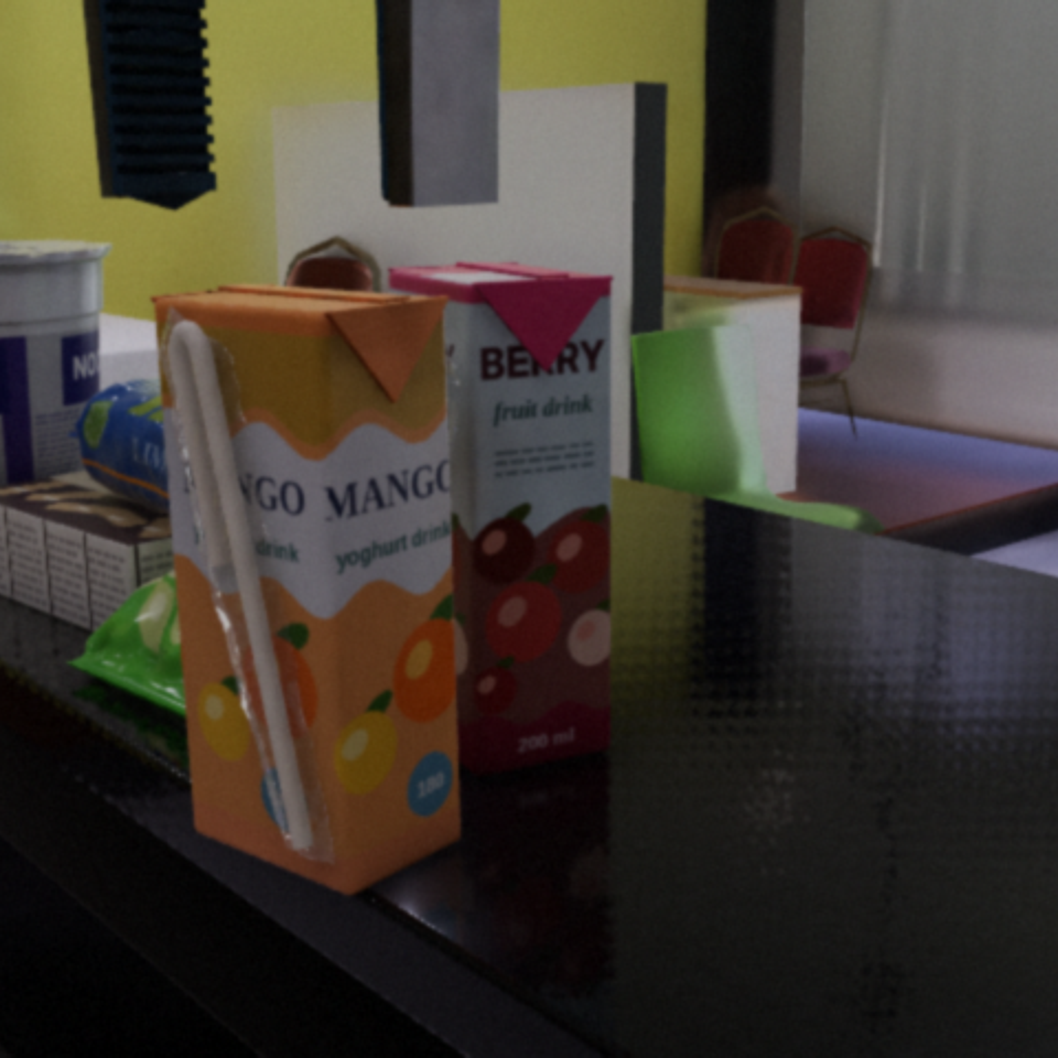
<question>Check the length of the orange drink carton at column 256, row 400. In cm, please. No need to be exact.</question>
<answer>12 cm, roughly.</answer>
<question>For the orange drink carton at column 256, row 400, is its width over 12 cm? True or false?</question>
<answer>false</answer>
